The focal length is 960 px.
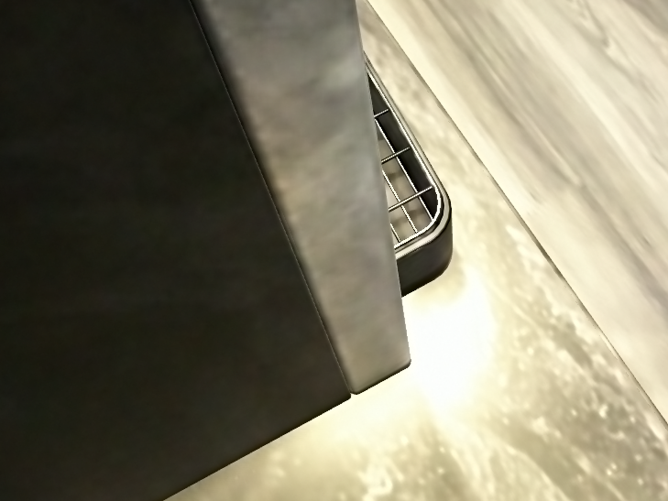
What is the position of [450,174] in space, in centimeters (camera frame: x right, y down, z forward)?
(6.0, -3.9, 49.6)

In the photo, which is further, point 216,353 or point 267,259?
point 216,353

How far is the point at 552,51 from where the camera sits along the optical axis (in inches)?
60.38

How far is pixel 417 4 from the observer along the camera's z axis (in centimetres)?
160.1

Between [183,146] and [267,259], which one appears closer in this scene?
[183,146]

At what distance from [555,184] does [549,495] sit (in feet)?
3.486

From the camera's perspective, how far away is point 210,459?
0.428 m

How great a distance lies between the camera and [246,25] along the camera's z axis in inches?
7.65

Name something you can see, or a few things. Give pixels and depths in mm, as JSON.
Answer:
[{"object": "metal rack", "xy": [378, 91], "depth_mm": 465}]

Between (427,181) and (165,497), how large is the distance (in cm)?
19.3

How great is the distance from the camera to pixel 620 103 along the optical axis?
1483 mm

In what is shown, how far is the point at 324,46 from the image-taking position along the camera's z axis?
0.213 meters

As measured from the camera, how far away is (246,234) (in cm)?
26.8

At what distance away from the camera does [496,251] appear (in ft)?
1.564

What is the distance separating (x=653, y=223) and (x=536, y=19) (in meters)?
0.398

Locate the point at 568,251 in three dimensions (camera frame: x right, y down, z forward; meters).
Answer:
(0.343, 0.001, 1.397)

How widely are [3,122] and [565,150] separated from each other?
135.0cm

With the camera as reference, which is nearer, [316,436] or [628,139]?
[316,436]
